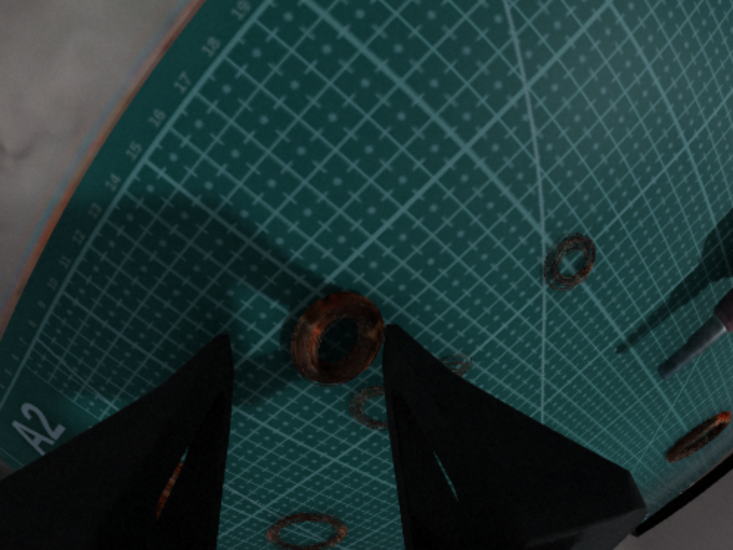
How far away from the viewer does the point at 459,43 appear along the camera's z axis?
0.281 feet

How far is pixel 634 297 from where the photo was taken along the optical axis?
0.458ft

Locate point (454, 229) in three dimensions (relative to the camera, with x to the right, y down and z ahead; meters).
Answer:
(0.022, -0.011, 0.110)

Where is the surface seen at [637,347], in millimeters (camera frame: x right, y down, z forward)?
(107, 31, 156)

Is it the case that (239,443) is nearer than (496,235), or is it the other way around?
(496,235)

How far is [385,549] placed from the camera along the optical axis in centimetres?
19.5

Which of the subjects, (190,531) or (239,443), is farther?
(239,443)

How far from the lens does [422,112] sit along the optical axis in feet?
0.306

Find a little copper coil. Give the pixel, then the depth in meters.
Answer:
(589, 258), 0.120 meters

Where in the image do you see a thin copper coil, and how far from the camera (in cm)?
(342,533), 17.6 cm

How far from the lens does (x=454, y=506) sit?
93 mm

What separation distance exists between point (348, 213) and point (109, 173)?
5.9cm

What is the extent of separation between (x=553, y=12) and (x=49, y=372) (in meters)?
0.180

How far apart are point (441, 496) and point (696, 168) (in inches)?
4.65

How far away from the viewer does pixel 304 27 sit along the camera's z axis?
82 mm

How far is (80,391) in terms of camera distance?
0.128 m

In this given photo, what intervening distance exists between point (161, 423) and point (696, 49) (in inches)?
5.99

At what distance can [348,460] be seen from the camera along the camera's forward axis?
15.5 cm

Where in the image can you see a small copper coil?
(339,307)

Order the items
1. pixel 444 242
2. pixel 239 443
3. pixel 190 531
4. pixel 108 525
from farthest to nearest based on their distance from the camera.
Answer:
pixel 239 443, pixel 444 242, pixel 190 531, pixel 108 525
